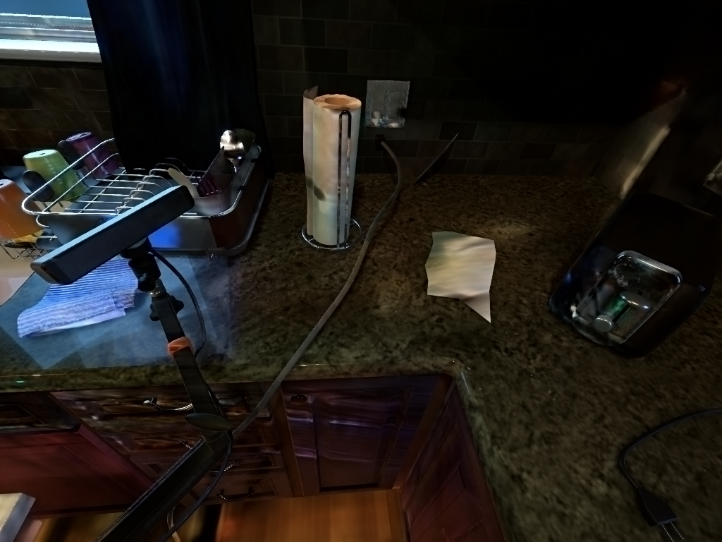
| est. distance the toaster at column 649, row 295 to the grey dish rack at column 113, row 200 (centimeters) | 102 |
| further back: the toaster at column 649, row 295 or the paper towel stand at column 337, row 249 | paper towel stand |
| greater camera distance (the point at column 670, row 281, the grey dish rack at column 113, row 200) | grey dish rack at column 113, row 200 |
